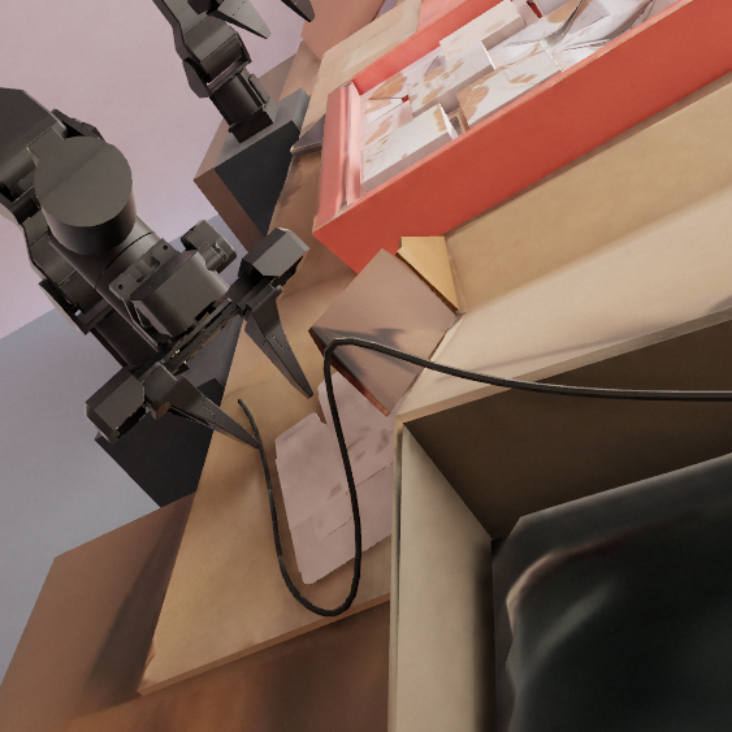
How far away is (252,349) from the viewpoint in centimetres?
82.0

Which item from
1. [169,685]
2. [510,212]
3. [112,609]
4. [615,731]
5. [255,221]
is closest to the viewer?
[615,731]

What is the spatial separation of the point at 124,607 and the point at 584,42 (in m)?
0.583

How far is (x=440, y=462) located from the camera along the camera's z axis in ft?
1.448

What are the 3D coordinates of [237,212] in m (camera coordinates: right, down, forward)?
(-0.301, -0.359, 2.227)

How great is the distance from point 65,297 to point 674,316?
0.552 m

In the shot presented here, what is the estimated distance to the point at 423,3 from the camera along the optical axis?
137.7 cm

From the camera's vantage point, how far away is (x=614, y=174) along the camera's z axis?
0.653 meters

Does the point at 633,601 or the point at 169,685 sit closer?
the point at 633,601

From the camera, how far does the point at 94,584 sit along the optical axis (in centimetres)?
68.0

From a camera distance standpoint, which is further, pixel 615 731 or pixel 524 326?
pixel 524 326

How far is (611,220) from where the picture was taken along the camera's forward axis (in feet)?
2.076

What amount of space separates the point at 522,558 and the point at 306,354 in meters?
0.386

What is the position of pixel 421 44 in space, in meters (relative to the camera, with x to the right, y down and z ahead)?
(0.061, -0.353, 1.053)

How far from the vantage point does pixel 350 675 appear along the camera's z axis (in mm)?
473

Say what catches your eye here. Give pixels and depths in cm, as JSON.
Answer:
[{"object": "black cable", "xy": [505, 382], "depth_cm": 39.6}]

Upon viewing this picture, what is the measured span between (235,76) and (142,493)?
124.8 cm

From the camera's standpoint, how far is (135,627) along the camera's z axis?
61.0 cm
